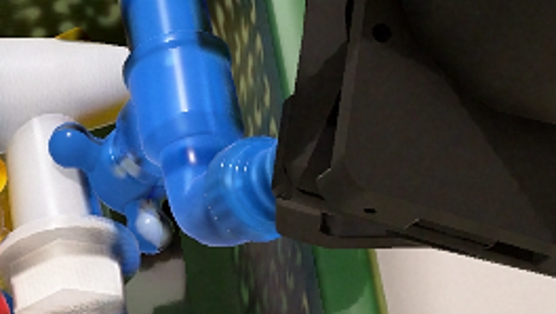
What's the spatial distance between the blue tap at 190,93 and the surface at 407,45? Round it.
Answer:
14 centimeters
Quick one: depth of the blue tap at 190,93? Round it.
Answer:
61 centimeters
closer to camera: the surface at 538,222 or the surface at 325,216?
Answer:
the surface at 538,222
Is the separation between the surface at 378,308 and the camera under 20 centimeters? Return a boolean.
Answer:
false
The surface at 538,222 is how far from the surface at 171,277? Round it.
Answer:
22 centimeters
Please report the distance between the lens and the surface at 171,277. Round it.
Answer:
69 centimeters
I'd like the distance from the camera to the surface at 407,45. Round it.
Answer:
48 centimeters
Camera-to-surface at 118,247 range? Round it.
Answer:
63 centimeters
